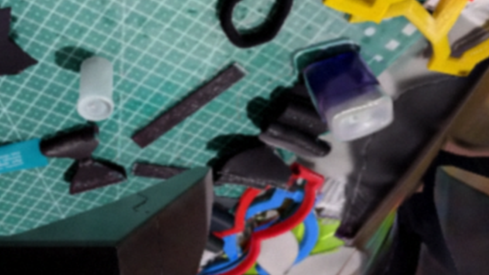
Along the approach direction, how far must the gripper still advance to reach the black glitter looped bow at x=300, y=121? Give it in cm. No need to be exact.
19 cm
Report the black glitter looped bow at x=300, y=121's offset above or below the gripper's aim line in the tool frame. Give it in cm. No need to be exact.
8 cm down
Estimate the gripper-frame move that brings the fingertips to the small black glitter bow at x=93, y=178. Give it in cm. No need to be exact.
12 cm left; 11 cm down; 19 cm forward
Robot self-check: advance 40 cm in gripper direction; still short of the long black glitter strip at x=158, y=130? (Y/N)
N
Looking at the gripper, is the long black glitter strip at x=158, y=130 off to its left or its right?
left
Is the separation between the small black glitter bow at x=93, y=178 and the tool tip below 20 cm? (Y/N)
N
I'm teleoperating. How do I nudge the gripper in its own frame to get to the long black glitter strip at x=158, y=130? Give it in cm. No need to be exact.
8 cm left; 8 cm down; 19 cm forward
